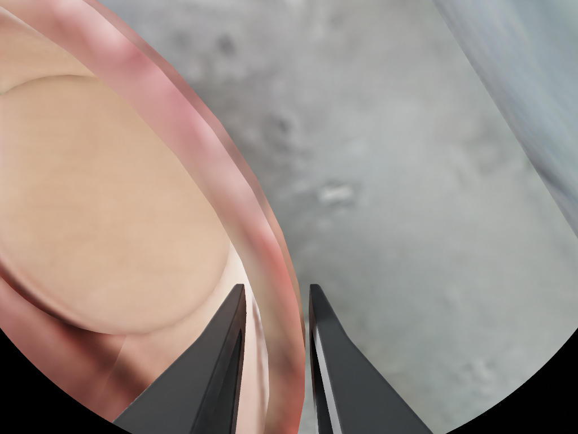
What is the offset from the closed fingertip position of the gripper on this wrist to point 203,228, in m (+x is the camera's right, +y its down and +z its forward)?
(-0.046, -0.021, 0.090)

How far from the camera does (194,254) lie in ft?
0.778

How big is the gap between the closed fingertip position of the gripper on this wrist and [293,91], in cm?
14.4

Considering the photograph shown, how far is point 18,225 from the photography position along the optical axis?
0.243 meters

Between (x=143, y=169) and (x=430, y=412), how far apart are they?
0.997ft

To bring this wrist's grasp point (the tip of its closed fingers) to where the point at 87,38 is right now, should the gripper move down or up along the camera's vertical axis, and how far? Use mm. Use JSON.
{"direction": "up", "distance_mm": 65}

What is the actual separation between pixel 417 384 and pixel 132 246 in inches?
9.87

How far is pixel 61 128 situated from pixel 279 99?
124mm

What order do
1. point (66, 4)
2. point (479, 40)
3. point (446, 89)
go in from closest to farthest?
point (66, 4) → point (479, 40) → point (446, 89)

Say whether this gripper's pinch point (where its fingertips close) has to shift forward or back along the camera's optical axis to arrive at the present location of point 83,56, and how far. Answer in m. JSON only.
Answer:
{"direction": "back", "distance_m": 0.055}

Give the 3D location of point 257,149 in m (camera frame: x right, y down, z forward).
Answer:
(-0.021, -0.044, 0.257)

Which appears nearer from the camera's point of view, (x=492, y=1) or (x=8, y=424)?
(x=8, y=424)

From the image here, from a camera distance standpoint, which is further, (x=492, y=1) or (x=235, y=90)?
(x=235, y=90)

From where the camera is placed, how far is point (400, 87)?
229mm

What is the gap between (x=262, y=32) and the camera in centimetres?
22.7

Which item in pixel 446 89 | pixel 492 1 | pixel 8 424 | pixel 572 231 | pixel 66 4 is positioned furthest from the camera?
pixel 572 231

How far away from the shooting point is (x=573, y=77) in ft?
0.384

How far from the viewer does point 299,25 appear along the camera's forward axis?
0.730 ft

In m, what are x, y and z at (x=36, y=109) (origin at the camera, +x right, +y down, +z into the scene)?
(-0.137, -0.058, 0.211)

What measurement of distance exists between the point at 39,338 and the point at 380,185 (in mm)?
247

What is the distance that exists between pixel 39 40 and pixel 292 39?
134 mm

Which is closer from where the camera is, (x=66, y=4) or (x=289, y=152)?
(x=66, y=4)

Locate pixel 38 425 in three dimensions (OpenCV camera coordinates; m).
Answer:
(-0.010, 0.008, 0.015)

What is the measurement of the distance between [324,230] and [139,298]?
0.132m

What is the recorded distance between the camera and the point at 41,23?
0.082 m

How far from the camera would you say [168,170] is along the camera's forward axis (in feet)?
0.711

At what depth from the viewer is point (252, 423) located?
137mm
